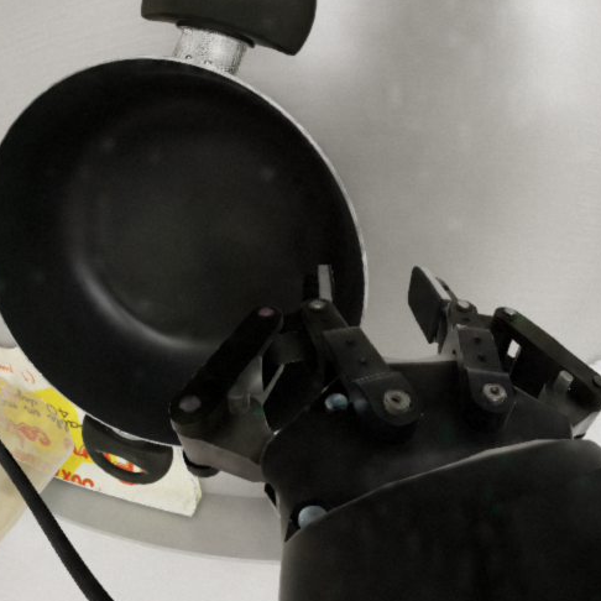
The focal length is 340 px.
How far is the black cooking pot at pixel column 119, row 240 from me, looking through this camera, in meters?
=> Approx. 0.254 m
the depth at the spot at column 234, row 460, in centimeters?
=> Approx. 7.7 cm
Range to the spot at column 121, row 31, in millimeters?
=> Approx. 175 mm
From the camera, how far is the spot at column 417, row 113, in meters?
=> Approx. 0.210 m
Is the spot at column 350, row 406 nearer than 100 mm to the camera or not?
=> Yes
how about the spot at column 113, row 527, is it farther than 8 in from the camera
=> Yes
